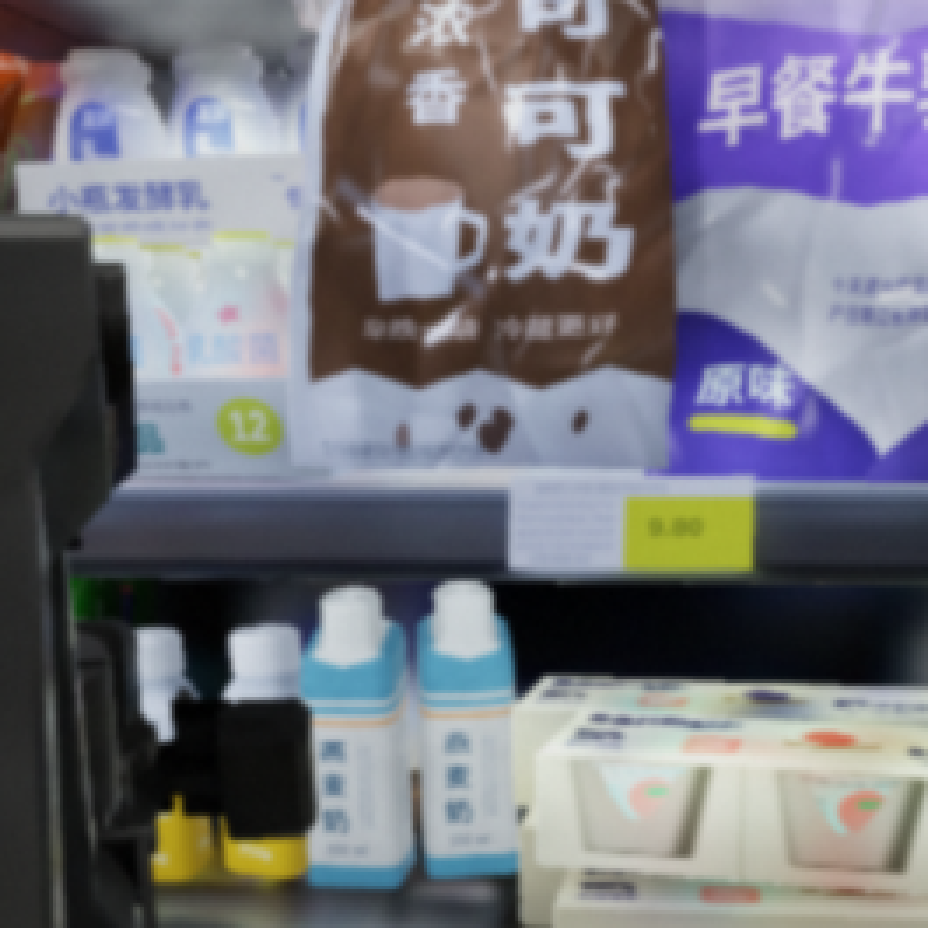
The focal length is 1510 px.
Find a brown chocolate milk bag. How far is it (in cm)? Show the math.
Pixel: (428, 253)
Endpoints: (298, 231), (672, 231)
Size in the image = 672 - 298 = 374 px
Actual size ≈ 14.2 cm
Distance = focal length * actual size / size in the image = 1510 * 14.2 / 374 = 57.3 cm
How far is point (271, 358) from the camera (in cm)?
62.5
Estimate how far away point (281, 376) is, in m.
0.62
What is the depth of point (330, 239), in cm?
56.9
